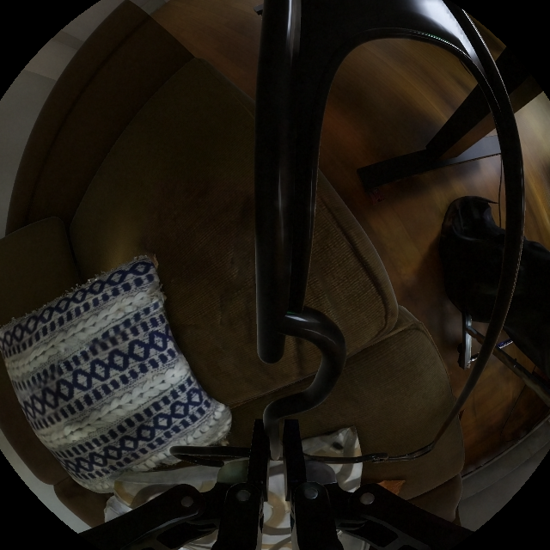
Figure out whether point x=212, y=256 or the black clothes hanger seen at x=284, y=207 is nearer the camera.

the black clothes hanger seen at x=284, y=207

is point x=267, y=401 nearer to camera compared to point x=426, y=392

no

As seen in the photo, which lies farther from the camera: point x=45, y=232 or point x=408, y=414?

point x=45, y=232

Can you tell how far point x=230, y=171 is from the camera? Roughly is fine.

around 30 centimeters

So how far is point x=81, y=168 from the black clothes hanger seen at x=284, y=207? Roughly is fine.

around 75 centimeters

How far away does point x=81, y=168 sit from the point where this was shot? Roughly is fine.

around 42 centimeters

